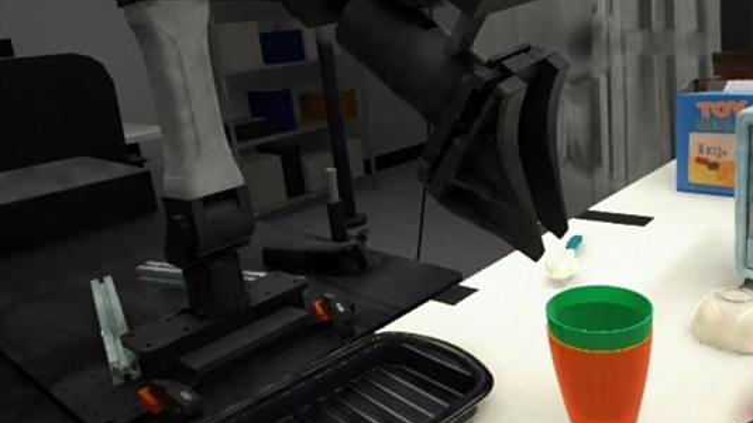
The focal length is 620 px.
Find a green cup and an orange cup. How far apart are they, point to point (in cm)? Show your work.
Green cup: pixel (588, 313), depth ≈ 49.8 cm
Orange cup: pixel (614, 381), depth ≈ 43.3 cm
Difference in the image plane ≈ 3.3 cm
Depth difference = 49.8 − 43.3 = 6.5 cm
Distance = √(difference in the image plane² + depth difference²) = √(3.3² + 6.5²) = 7.3 cm
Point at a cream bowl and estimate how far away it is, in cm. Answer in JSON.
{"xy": [714, 322], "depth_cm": 56.6}
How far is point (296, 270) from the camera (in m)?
0.924
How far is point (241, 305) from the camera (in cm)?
69.3
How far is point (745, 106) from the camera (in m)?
0.932
